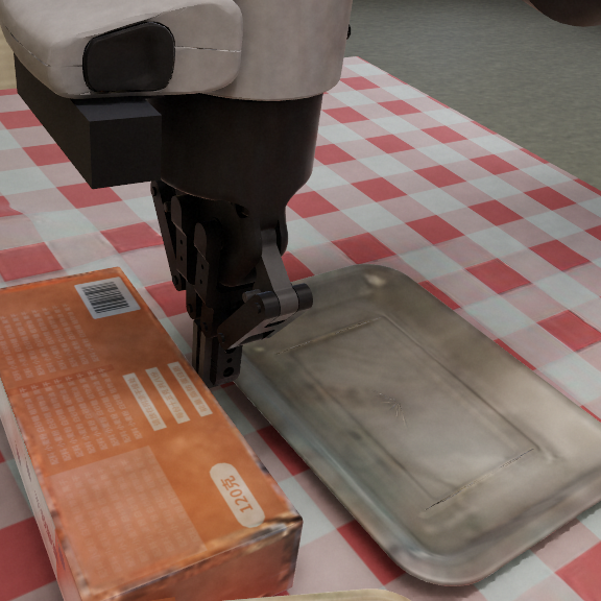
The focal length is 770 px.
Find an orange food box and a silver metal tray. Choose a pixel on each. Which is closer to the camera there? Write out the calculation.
Orange food box: at (102, 439), depth ≈ 36.2 cm
Silver metal tray: at (386, 432), depth ≈ 46.5 cm
Comparison: 36.2 < 46.5
Closer to the camera: orange food box
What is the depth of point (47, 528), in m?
0.34
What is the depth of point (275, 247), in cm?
34.0
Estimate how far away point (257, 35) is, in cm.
27.6
